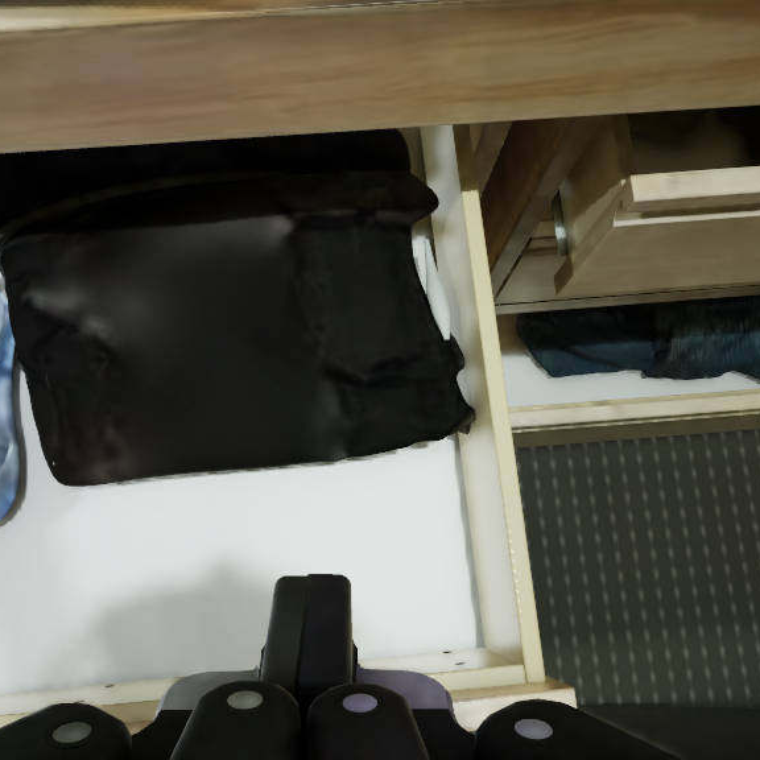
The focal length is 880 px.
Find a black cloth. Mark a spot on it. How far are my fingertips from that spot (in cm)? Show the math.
Where the fingertips would meet: at (312, 632), depth ~ 14.5 cm
Black cloth: at (329, 277), depth ~ 66.4 cm
Ahead = object depth - fingertip depth = 66.4 - 14.5 = 51.9 cm
Right of the fingertips ~ 0.1 cm
Down from the fingertips ~ -11.8 cm
Distance = sqrt(ahead**2 + right**2 + down**2) = sqrt(51.9**2 + 0.1**2 + (-11.8)**2) = 53.2 cm
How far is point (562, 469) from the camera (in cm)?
128.8
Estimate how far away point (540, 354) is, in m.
1.224
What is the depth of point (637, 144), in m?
0.784
